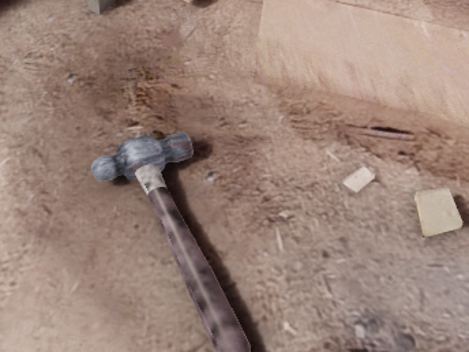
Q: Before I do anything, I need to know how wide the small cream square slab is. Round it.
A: around 0.04 m
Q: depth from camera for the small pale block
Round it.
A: around 1.02 m
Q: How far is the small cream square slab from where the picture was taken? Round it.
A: around 0.99 m
